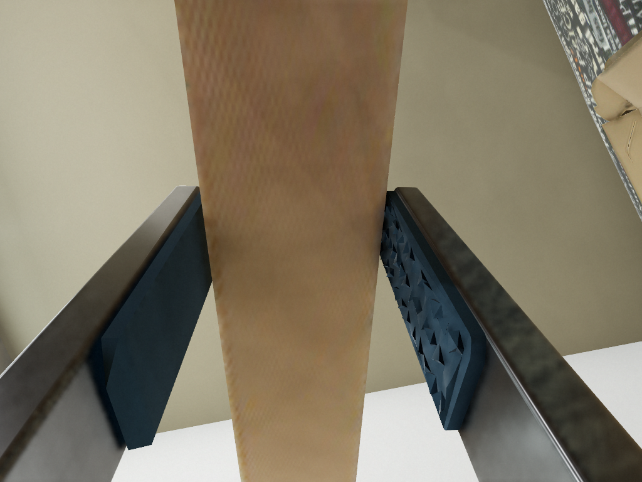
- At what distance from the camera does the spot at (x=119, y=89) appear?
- 100.8 cm
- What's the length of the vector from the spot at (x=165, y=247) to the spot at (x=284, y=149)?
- 2.9 cm
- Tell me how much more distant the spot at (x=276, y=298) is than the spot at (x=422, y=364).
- 2.6 cm
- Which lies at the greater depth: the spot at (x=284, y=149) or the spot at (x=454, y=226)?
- the spot at (x=454, y=226)
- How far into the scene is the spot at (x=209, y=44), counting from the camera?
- 6.1 cm
